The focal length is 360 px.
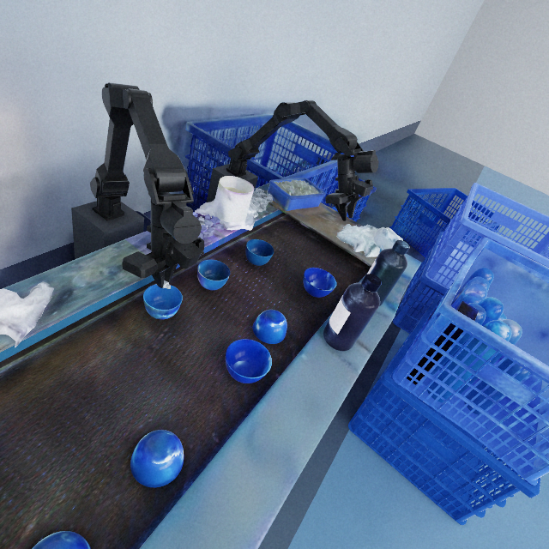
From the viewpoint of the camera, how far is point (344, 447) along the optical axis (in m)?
1.59

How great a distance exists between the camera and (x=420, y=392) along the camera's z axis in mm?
1394

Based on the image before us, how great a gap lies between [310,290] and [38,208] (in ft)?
3.56

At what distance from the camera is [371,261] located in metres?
1.27

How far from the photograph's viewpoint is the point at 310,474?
4.791 ft

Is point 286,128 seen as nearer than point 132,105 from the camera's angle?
No

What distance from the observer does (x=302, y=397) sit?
30.55 inches

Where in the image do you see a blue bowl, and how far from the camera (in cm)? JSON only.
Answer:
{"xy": [163, 303], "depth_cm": 89.3}

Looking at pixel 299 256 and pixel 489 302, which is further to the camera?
pixel 489 302

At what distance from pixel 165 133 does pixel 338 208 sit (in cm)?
99.7

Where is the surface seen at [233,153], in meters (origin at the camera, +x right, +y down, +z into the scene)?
(-0.164, -0.487, 1.450)

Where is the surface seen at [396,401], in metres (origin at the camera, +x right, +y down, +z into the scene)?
(0.634, 0.656, 1.873)

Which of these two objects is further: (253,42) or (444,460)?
(253,42)

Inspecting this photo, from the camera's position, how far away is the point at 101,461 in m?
0.60

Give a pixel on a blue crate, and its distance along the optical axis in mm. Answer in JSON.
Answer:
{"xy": [446, 251], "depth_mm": 2004}

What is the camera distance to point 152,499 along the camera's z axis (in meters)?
0.58

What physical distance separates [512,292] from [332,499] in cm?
125.5

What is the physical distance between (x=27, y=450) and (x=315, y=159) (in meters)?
2.11

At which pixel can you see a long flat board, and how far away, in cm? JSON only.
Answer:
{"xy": [321, 220], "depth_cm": 139.9}

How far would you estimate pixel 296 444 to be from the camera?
2.268 feet

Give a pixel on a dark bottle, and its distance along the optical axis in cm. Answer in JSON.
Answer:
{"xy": [340, 339], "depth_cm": 88.4}
